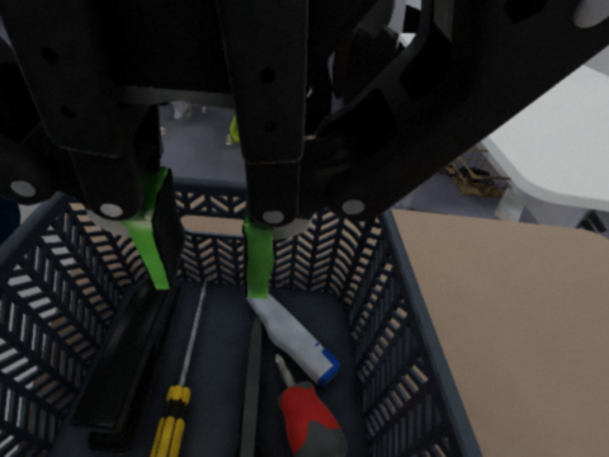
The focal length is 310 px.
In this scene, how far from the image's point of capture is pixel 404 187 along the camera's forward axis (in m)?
0.073

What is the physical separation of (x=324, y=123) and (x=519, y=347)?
1.035 ft

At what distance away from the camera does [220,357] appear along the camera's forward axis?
0.245 meters

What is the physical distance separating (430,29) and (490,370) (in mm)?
298

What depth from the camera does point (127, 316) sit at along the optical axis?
0.208m

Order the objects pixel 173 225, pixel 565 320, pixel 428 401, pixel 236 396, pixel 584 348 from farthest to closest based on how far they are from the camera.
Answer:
pixel 565 320 > pixel 584 348 > pixel 236 396 > pixel 428 401 > pixel 173 225

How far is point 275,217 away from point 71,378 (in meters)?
0.225

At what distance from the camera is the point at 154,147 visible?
0.271ft

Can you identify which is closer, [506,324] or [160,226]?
[160,226]

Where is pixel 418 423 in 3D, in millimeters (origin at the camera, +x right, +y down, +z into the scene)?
(52, 92, 155)

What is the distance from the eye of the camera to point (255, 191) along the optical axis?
0.231ft

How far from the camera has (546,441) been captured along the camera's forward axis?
0.249 metres

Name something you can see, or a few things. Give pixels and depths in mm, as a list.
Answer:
- correction tape (289, 342): 246 mm
- stubby screwdriver (306, 417): 194 mm
- long screwdriver (178, 395): 202 mm
- black stapler (126, 372): 180 mm

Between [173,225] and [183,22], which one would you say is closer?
[183,22]

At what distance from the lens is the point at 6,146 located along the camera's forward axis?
5.7 centimetres

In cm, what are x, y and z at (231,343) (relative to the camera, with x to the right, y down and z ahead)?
(-6.3, 9.7, 25.5)

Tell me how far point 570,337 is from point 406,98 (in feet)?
1.185

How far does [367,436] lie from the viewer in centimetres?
22.1
